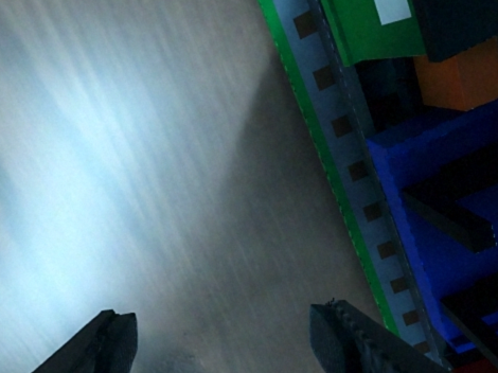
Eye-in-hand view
In order to align with the point at [464, 96], should the arm translate left or right? right
The point at [125, 57] — how much sideways and how much up or down to line up? left by 4.0 centimeters and up by 6.5 centimeters
Which direction, up or down in its own view, must the hand go to point right at the point at [464, 96]? up
